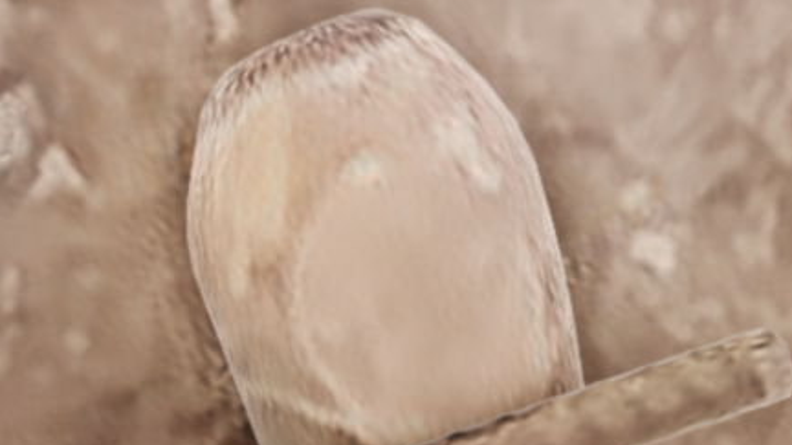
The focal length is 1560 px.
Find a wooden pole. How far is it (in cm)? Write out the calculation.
Position in the image: (422, 218)
Edge pixels: (202, 292), (538, 174)
Apparent span = √((538 - 202)² + (292 - 174)²) = 356 px
True span ≈ 5.0 cm
Distance from the camera = focal length · true span / apparent span = 1560 · 5.0 / 356 = 21.9 cm
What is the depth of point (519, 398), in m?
0.212
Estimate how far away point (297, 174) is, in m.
0.207
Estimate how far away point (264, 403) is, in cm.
22.1
